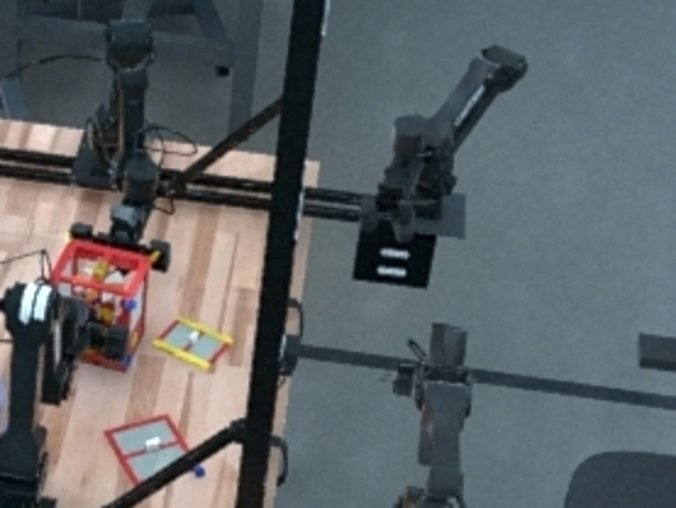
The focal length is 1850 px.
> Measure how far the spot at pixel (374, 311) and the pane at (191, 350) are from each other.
~1.36 m
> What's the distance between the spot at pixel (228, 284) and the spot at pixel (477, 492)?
~0.99 m
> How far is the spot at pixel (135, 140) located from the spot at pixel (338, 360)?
~1.29 m
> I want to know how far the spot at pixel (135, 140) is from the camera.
~3.19 m
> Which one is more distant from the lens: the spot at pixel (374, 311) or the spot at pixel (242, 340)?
the spot at pixel (374, 311)
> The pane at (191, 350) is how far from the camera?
~3.20 m
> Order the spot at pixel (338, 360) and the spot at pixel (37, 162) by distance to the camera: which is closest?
the spot at pixel (37, 162)
